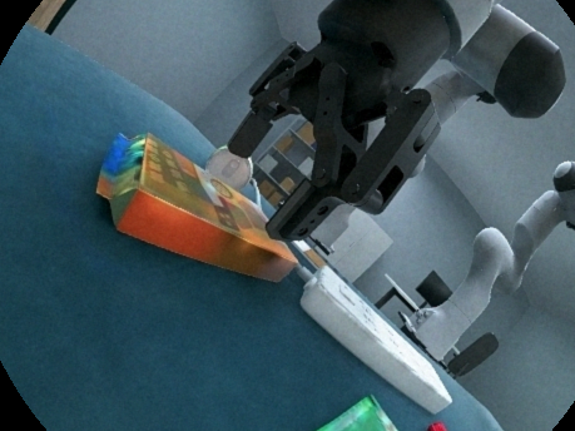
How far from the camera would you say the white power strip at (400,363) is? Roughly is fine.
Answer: 16 centimetres
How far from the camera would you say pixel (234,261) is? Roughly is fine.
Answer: 15 centimetres
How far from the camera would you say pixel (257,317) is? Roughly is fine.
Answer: 13 centimetres
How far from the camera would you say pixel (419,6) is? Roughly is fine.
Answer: 7 centimetres
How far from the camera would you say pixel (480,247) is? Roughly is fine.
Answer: 46 centimetres
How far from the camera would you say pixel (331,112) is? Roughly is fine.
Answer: 10 centimetres
